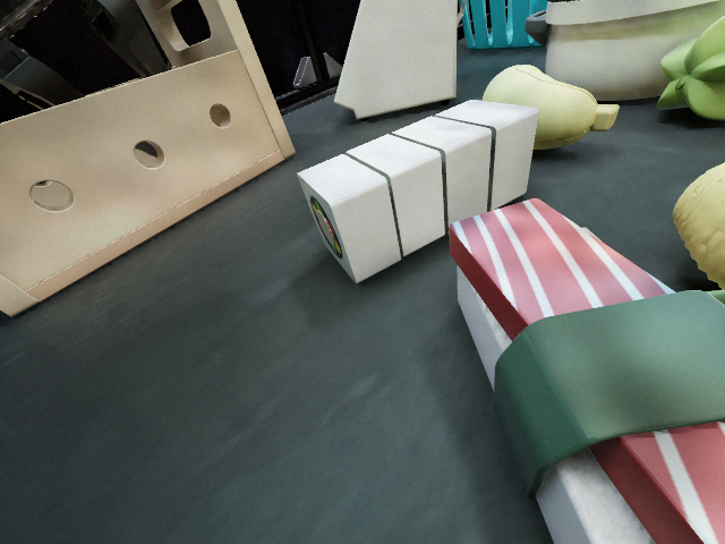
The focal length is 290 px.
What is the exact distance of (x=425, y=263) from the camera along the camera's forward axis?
0.118 metres

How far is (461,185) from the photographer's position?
0.115 meters

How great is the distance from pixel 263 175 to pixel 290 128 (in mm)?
125

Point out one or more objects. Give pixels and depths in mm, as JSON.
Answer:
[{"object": "wooden toolbox", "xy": [190, 126], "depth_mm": 192}, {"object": "white sushi slice", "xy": [467, 158], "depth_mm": 109}]

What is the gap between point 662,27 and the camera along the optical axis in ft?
0.506

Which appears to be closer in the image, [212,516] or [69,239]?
[212,516]

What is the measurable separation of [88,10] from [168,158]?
0.390 feet

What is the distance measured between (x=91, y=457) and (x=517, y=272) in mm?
131

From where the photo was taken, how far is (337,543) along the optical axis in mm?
62

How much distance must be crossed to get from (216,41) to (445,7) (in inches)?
6.60

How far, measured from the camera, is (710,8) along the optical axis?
0.145 metres

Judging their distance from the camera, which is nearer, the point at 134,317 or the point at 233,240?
the point at 134,317

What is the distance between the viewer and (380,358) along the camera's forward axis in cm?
9.1

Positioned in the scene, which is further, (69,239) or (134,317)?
(69,239)

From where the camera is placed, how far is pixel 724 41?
128mm

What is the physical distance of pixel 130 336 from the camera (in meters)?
0.127

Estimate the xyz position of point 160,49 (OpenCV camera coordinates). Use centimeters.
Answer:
(-21.5, -23.7, 31.1)

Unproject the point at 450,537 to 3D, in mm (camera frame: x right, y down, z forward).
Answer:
(18, 53, 58)
